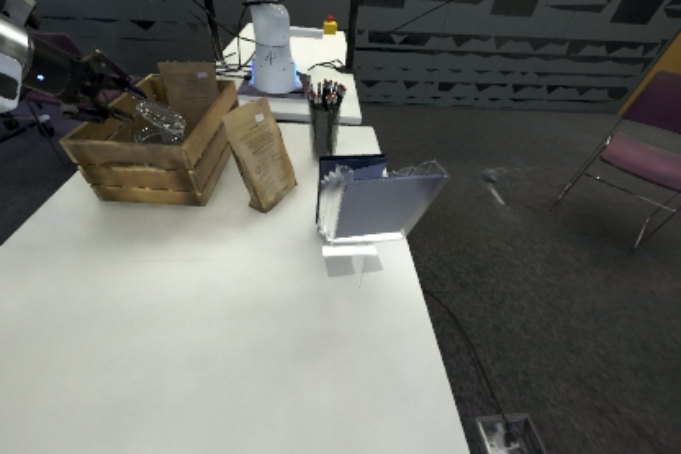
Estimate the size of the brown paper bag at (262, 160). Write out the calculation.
True size ≈ 20.4 cm
Edge pixels: (244, 104), (276, 204)
Apparent size = √((276 - 244)² + (204 - 104)²) = 105 px
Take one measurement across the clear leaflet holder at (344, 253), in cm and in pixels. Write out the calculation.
True size ≈ 14.5 cm
Edge pixels: (324, 175), (405, 236)
Apparent size = √((405 - 324)² + (236 - 175)²) = 101 px
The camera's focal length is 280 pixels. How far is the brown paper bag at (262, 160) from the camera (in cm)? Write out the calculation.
Depth = focal length × true size / apparent size = 280 × 20.4 / 105 = 54.4 cm
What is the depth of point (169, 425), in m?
0.339
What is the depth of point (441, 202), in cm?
184.2
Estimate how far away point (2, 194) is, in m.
1.618
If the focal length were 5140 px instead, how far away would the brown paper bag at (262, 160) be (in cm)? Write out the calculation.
Depth = focal length × true size / apparent size = 5140 × 20.4 / 105 = 998.6 cm
